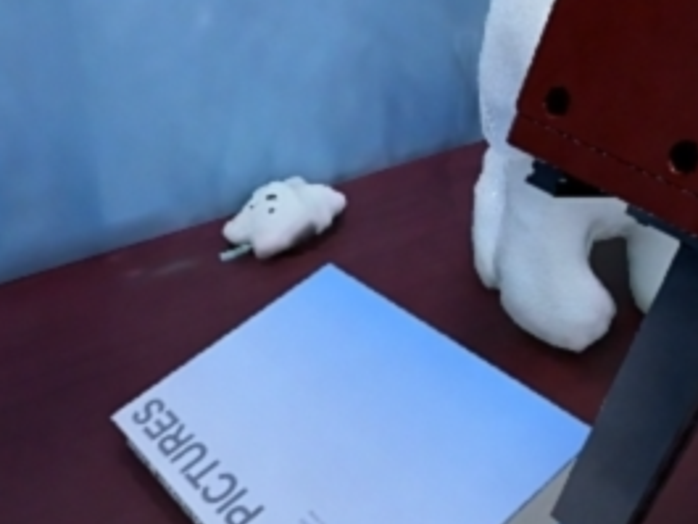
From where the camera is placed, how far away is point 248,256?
49.1cm

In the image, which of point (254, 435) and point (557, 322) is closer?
point (254, 435)

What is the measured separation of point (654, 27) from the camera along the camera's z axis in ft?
0.441

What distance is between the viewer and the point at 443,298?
1.460 ft

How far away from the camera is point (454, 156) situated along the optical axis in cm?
59.7

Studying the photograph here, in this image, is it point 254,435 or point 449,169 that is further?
point 449,169

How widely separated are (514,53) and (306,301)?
0.453 feet

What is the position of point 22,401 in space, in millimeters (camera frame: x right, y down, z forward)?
(-156, 67, 386)

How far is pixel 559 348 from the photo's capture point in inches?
15.92

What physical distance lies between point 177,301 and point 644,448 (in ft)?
0.963

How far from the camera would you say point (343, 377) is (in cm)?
33.4

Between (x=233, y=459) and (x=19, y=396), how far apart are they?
5.38 inches

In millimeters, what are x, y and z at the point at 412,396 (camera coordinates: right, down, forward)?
(24, 53, 320)

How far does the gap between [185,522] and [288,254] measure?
20.4 cm

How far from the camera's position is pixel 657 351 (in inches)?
8.35

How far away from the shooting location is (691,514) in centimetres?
31.4
